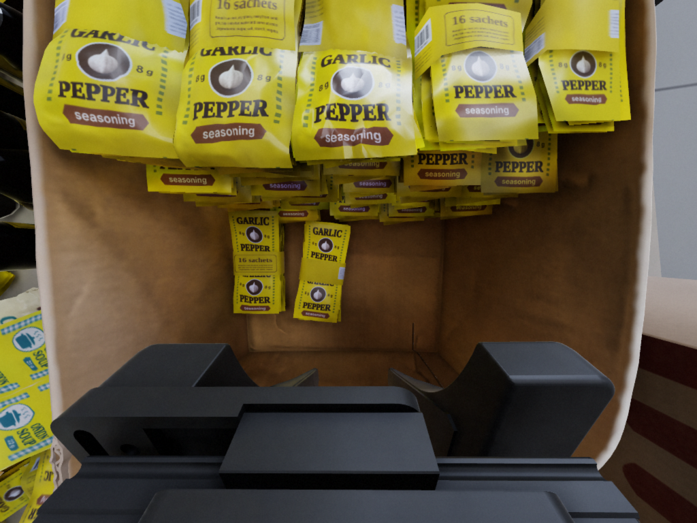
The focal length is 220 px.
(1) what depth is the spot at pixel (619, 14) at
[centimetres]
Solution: 14.8 centimetres
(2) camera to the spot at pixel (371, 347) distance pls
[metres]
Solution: 0.373 metres
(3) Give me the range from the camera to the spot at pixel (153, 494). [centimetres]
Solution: 3.1 centimetres
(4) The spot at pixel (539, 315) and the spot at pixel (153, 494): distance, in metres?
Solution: 0.295 metres
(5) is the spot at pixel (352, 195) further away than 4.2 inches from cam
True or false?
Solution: true
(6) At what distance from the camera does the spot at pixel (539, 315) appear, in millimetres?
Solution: 222 millimetres
